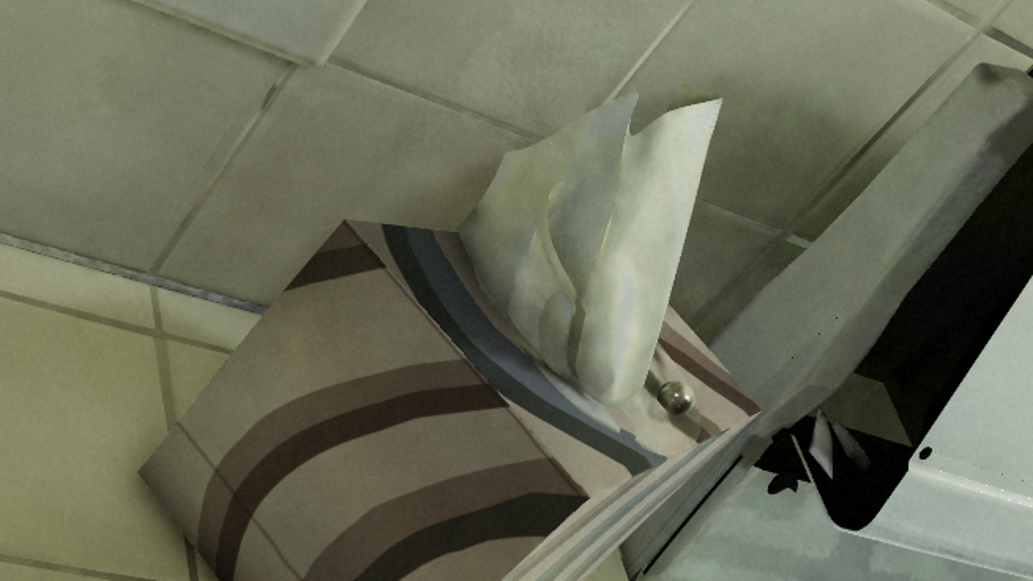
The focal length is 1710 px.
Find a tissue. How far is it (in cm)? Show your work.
Location: (574, 228)
Edge pixels: (481, 200), (681, 254)
Span in the image = sqrt((681 - 481)^2 + (254 - 200)^2) = 207 px
True span: about 6.1 cm
Distance = focal length * true span / span in the image = 1710 * 6.1 / 207 = 50.4 cm
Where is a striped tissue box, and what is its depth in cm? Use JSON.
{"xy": [417, 453], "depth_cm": 48.8}
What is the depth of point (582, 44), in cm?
58.3
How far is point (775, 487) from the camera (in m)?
0.65
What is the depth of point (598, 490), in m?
0.47
